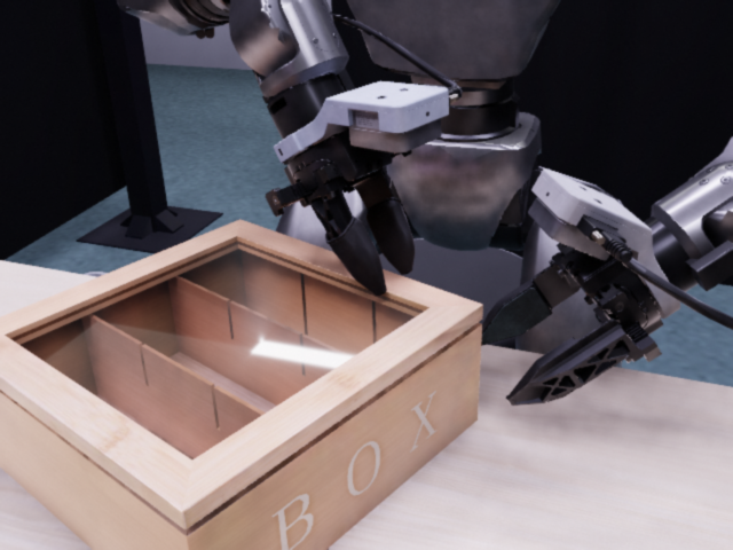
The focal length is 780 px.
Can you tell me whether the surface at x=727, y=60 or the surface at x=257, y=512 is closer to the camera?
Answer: the surface at x=257, y=512
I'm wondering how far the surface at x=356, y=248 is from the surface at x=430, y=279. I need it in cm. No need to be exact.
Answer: 64 centimeters
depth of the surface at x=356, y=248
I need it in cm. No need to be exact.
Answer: 48 centimeters
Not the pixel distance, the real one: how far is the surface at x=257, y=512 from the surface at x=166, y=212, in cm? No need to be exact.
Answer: 211 centimeters
